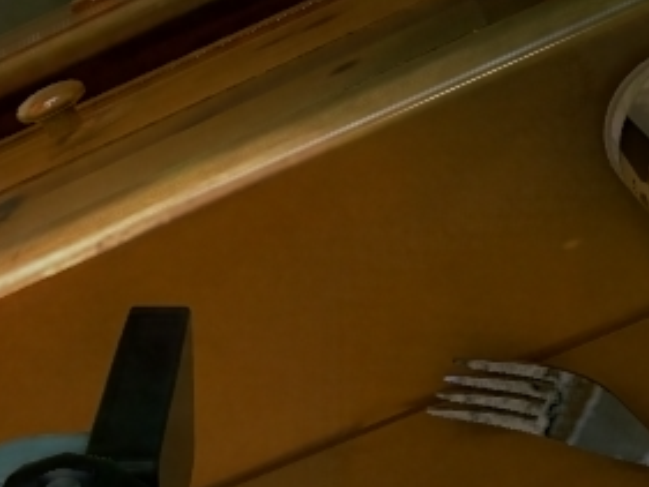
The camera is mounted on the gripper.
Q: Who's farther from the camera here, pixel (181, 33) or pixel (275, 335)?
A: pixel (181, 33)
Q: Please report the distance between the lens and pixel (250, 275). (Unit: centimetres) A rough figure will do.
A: 37
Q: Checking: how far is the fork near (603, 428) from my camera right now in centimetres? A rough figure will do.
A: 38
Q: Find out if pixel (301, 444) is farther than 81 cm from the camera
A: no
